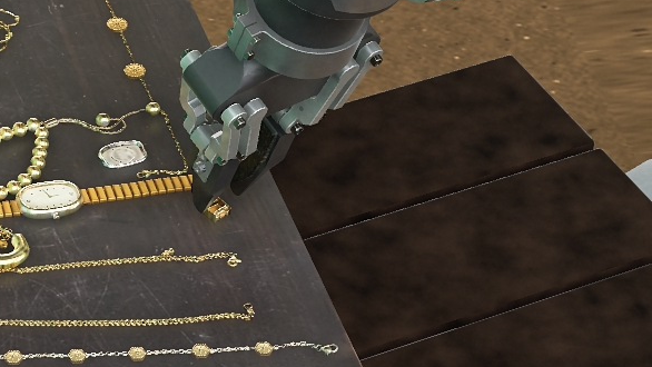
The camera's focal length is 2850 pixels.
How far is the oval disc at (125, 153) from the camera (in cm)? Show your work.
True size ≈ 2.2 cm
Opposite edges: (100, 158), (144, 150)
Size in the image = sqrt((144 - 100)^2 + (158 - 150)^2) = 45 px
Distance from the camera = focal length * true size / size in the image = 2850 * 2.2 / 45 = 139.3 cm
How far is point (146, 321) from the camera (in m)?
1.275
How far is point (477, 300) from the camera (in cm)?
167.3
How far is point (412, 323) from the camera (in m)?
1.655
